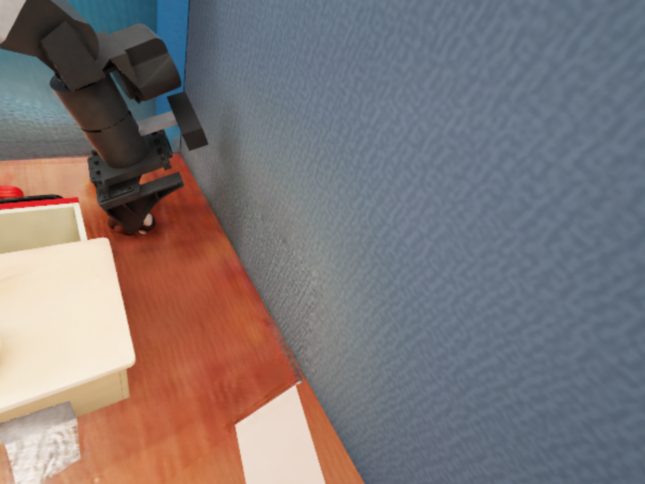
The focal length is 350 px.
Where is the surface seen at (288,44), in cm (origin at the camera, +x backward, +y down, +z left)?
(-35.4, -19.8, 3.4)

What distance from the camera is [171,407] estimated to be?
39.2 cm

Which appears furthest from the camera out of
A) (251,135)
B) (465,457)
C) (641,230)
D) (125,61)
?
(251,135)

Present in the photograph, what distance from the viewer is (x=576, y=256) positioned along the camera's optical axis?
192 mm

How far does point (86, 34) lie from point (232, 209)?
0.277 meters

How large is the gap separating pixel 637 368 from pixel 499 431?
0.348ft

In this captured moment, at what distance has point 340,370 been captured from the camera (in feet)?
1.314

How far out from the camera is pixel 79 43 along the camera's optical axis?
316 mm

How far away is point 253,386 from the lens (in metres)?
0.437

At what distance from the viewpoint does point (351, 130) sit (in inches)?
12.14

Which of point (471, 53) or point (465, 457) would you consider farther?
point (465, 457)

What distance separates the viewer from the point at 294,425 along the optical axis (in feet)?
1.382

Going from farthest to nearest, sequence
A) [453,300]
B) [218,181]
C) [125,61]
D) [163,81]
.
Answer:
1. [218,181]
2. [163,81]
3. [125,61]
4. [453,300]

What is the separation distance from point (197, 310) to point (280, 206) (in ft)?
0.617

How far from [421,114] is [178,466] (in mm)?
399

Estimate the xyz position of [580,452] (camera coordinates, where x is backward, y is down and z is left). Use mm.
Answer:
(-212, 125, -154)

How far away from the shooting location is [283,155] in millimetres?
403

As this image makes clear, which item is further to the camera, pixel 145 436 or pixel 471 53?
pixel 145 436

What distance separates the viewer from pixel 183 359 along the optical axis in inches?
16.98

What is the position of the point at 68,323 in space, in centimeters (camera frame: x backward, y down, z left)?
(-32.2, 7.4, 23.1)

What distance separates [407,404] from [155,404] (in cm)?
27.2

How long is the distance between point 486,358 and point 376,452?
0.200 metres

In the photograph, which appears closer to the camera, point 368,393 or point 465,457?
point 465,457
